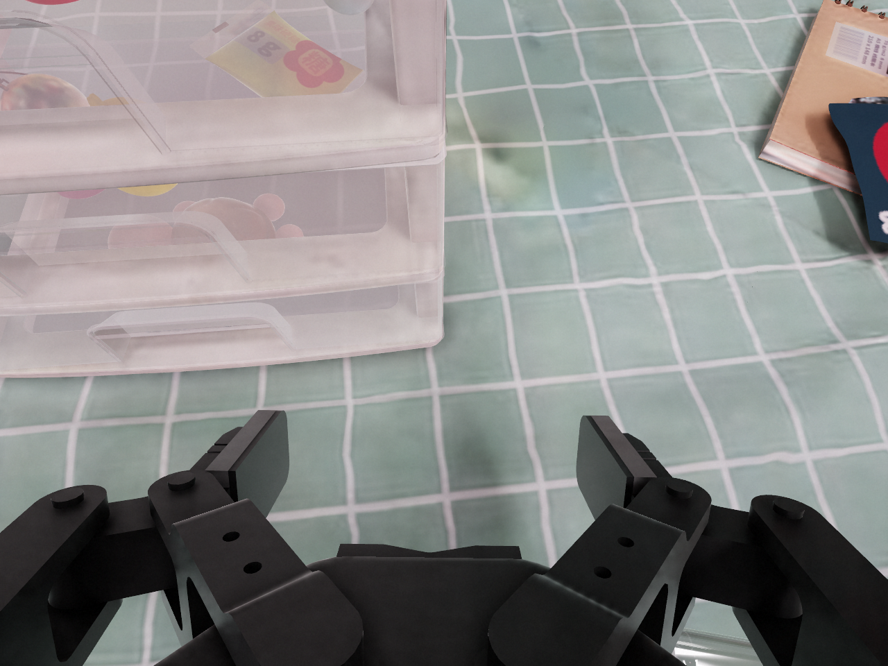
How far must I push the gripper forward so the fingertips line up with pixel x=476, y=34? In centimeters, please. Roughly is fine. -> 24 centimeters.
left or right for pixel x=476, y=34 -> Right.
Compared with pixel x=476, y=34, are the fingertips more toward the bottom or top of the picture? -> Bottom.
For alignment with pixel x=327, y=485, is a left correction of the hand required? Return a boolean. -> True
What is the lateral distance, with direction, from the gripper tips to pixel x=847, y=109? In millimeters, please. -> Right: 229 millimeters.
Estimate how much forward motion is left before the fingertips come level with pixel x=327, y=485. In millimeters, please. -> 52 millimeters.
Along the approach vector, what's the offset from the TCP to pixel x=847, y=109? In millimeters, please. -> 166 millimeters.
